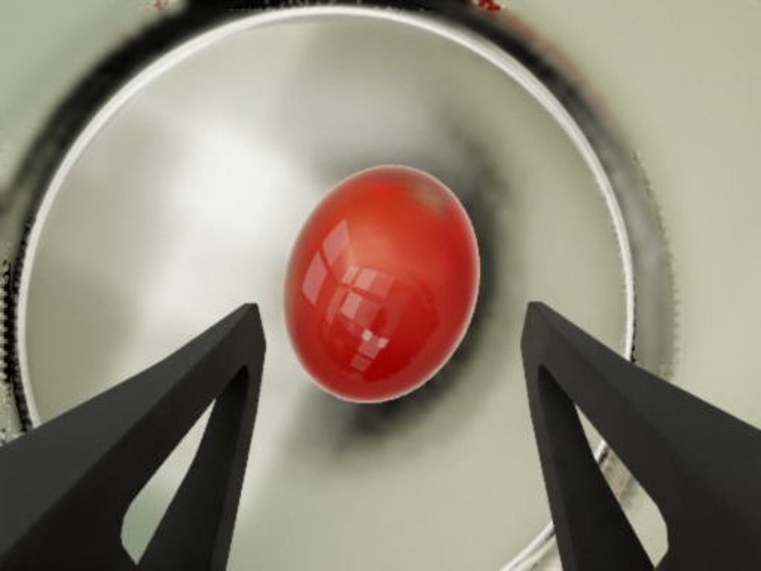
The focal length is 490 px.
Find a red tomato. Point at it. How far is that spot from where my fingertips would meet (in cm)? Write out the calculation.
Where the fingertips would meet: pixel (392, 322), depth ~ 11.9 cm
Red tomato: pixel (360, 283), depth ~ 12.9 cm
Forward = object depth - fingertip depth = 12.9 - 11.9 = 1.0 cm
Right of the fingertips ~ -0.8 cm
Down from the fingertips ~ -0.9 cm
Distance = sqrt(forward**2 + right**2 + down**2) = sqrt(1.0**2 + (-0.8)**2 + (-0.9)**2) = 1.6 cm
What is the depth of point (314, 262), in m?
0.14
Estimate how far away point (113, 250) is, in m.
0.17
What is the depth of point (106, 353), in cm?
17.3
